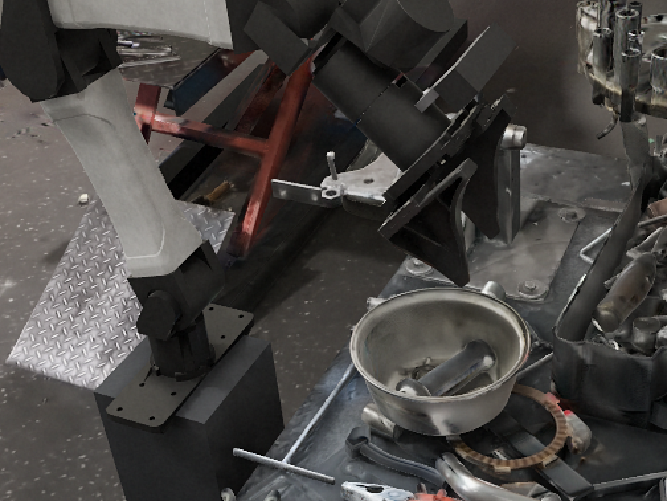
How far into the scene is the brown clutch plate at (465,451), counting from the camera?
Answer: 95.9 centimetres
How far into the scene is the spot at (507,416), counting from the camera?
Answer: 100.3 centimetres
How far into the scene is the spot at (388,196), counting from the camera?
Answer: 83.3 centimetres
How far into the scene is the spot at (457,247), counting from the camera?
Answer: 82.6 centimetres
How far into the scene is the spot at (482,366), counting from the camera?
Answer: 103.2 centimetres
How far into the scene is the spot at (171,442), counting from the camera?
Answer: 110.6 centimetres
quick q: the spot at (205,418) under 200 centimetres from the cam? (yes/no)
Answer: Yes
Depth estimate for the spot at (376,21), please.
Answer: 77.0 centimetres
